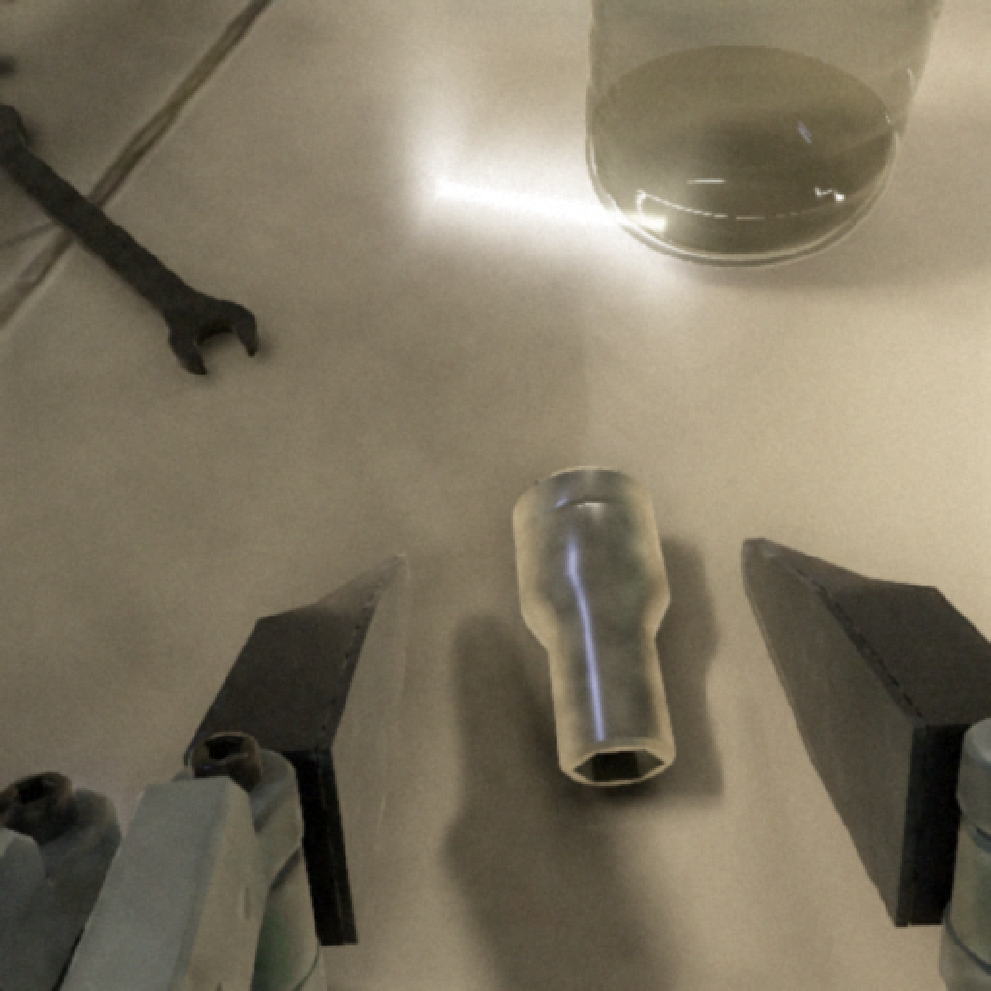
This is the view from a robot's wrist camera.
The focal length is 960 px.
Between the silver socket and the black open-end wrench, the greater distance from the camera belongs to the black open-end wrench.
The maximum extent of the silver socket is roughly 44 mm.
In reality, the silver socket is 18 mm wide.
